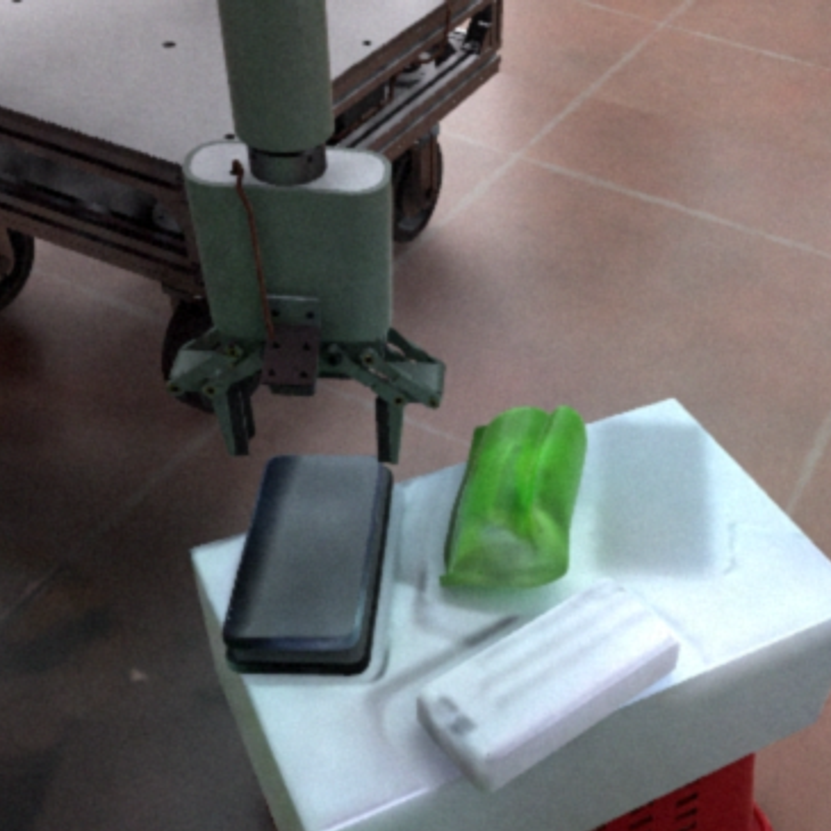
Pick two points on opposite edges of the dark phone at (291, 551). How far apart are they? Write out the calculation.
Real size ≈ 7.6 cm
Edge pixels: (244, 544), (370, 563)
Apparent size = √((370 − 244)² + (563 − 544)²) = 127 px
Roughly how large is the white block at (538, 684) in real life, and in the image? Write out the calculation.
Real size ≈ 13.7 cm
Edge pixels: (441, 750), (648, 612)
Apparent size = √((648 − 441)² + (750 − 612)²) = 249 px
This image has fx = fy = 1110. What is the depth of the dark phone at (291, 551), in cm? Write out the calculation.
Depth = focal length × real size / apparent size = 1110 × 7.6 / 127 = 66.4 cm
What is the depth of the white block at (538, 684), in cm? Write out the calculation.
Depth = focal length × real size / apparent size = 1110 × 13.7 / 249 = 61.1 cm
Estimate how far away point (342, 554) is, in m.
0.650
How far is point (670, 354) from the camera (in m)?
1.388
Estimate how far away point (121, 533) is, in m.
1.107
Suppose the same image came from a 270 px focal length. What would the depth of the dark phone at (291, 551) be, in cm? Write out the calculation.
Depth = focal length × real size / apparent size = 270 × 7.6 / 127 = 16.2 cm
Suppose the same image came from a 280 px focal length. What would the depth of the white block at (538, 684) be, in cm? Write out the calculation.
Depth = focal length × real size / apparent size = 280 × 13.7 / 249 = 15.4 cm
